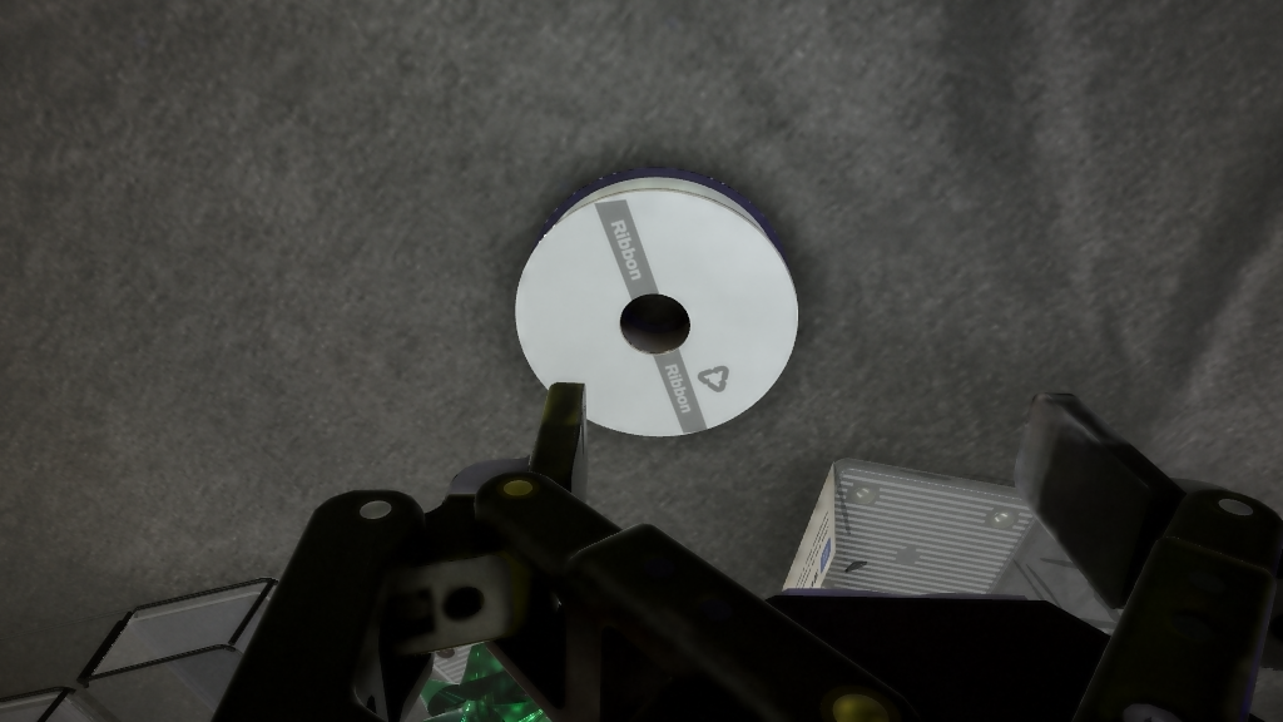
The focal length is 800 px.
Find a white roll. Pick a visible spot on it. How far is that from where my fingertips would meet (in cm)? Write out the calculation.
Where the fingertips would meet: pixel (796, 403), depth ~ 17.0 cm
White roll: pixel (701, 232), depth ~ 21.9 cm
Forward = object depth - fingertip depth = 21.9 - 17.0 = 4.9 cm
Right of the fingertips ~ -1.7 cm
Down from the fingertips ~ -4.4 cm
Distance = sqrt(forward**2 + right**2 + down**2) = sqrt(4.9**2 + (-1.7)**2 + (-4.4)**2) = 6.8 cm
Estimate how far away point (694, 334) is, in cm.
23.6
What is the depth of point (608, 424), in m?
0.256
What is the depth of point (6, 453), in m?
0.306
